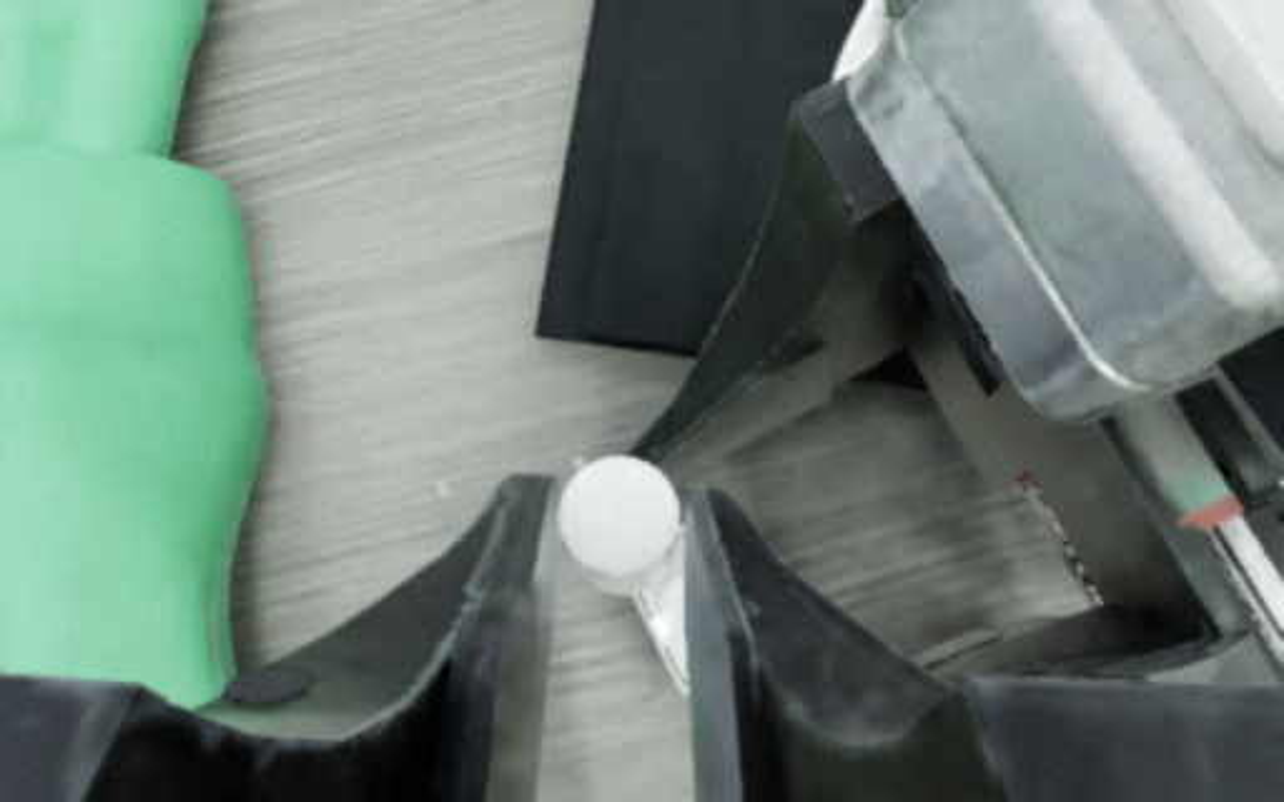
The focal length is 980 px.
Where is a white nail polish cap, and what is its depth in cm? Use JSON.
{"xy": [635, 527], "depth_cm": 12.6}
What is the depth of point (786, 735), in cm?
7.1
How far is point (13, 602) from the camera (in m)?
0.194
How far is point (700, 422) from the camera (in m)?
0.200
